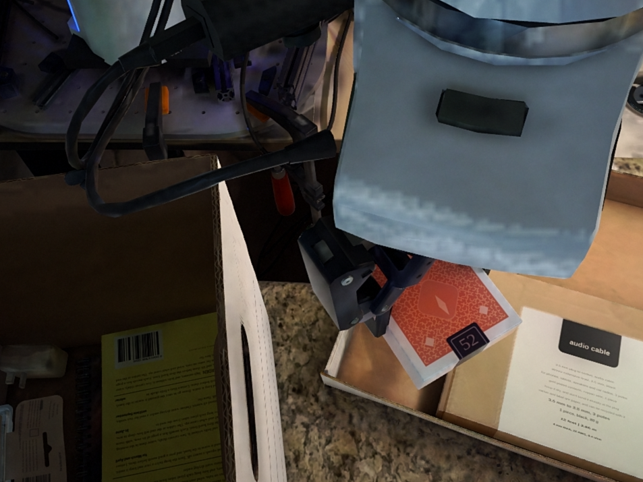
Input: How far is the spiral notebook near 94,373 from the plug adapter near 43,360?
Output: 49mm.
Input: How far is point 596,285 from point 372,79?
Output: 559mm.
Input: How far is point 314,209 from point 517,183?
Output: 635mm.
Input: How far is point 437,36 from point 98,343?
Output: 563mm.
